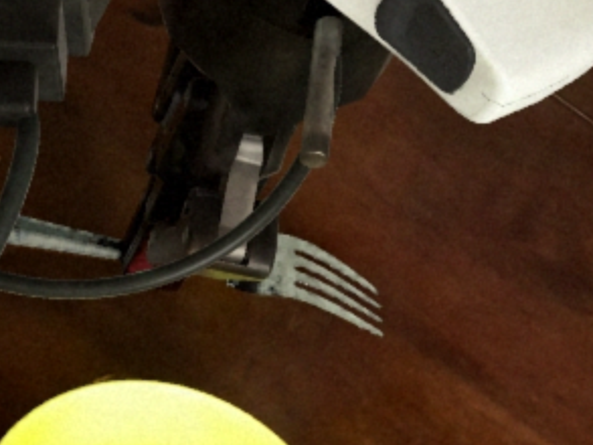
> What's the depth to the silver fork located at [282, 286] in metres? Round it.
0.69
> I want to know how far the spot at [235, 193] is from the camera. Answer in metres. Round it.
0.59
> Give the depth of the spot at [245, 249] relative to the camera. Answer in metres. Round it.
0.60
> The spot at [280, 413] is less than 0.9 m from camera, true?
yes
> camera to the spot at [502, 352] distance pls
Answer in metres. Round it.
0.77
